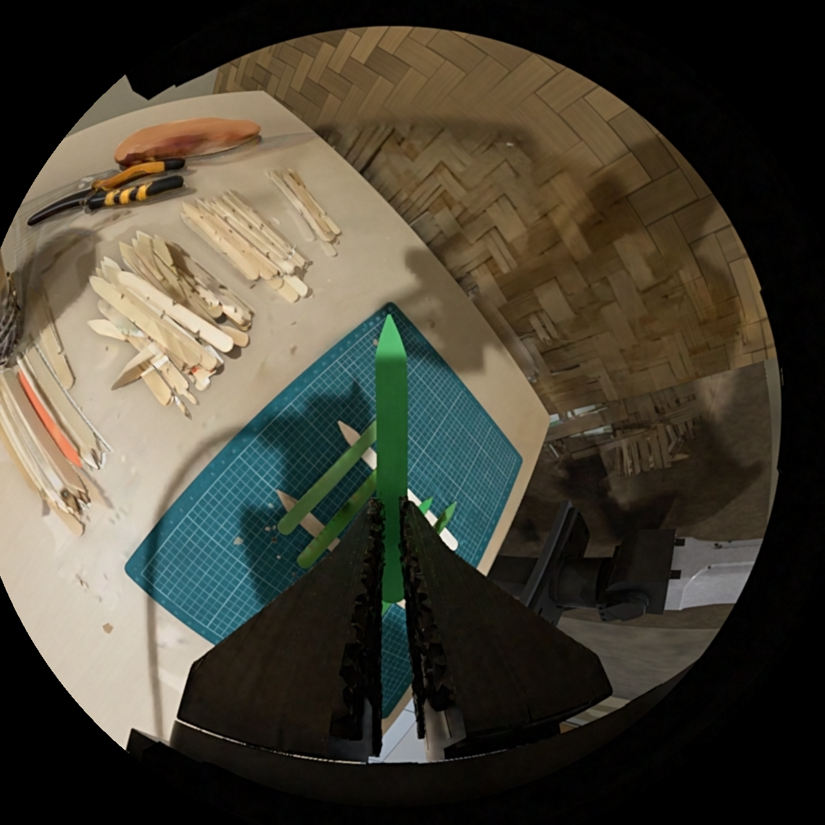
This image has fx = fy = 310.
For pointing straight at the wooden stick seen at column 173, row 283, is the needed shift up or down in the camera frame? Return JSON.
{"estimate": "up"}
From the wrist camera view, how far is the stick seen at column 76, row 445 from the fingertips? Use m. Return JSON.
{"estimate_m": 0.189}
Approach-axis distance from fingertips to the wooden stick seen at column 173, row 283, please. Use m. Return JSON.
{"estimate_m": 0.098}
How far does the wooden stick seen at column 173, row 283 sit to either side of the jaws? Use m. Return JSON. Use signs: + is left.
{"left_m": 0.140}
